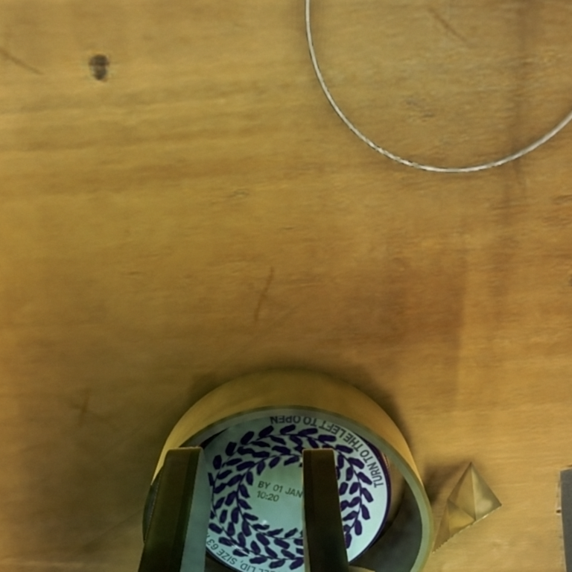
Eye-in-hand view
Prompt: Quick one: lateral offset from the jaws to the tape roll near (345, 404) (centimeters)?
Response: right: 2.3 cm

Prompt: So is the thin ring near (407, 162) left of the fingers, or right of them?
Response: right

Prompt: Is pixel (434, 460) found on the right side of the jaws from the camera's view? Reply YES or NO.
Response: YES

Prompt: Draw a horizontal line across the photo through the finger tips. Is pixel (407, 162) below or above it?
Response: above

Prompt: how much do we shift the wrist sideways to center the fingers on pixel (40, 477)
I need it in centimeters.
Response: left: 7.3 cm

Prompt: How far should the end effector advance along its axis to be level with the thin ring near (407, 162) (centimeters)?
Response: 6.6 cm

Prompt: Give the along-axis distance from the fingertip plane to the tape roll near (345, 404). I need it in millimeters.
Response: 33 mm

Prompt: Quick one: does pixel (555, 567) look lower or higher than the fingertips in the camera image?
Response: lower

